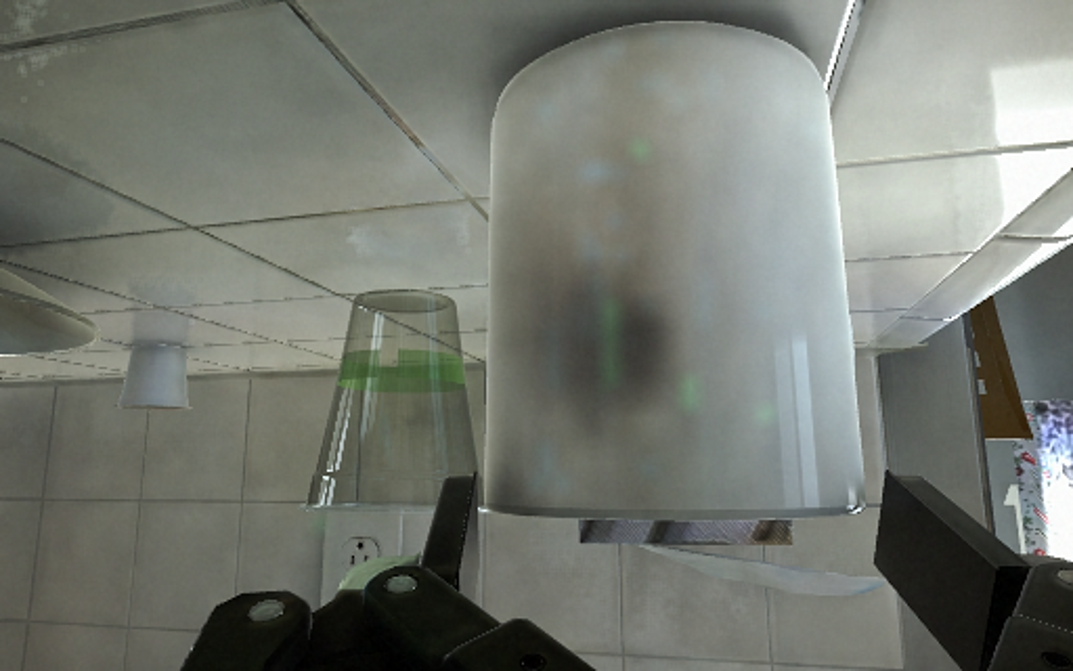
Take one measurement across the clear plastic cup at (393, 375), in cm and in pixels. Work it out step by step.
Physical size ≈ 11.0 cm
Edge pixels: (393, 289), (393, 515)
Apparent size = 515 - 289 = 226 px
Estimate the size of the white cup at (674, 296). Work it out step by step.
Physical size ≈ 9.7 cm
Edge pixels: (674, 20), (674, 519)
Apparent size = 519 - 20 = 499 px
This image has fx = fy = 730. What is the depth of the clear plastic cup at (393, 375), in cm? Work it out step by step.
Depth = focal length × physical size / apparent size = 730 × 11.0 / 226 = 35.5 cm
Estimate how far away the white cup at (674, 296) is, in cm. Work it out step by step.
Depth = focal length × physical size / apparent size = 730 × 9.7 / 499 = 14.2 cm
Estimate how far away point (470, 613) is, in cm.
9.9
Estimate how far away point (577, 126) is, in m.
0.147
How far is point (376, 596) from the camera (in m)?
0.103
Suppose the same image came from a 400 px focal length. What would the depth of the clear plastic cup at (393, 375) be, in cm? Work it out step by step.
Depth = focal length × physical size / apparent size = 400 × 11.0 / 226 = 19.5 cm
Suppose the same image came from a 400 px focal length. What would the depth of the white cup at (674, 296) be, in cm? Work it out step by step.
Depth = focal length × physical size / apparent size = 400 × 9.7 / 499 = 7.8 cm
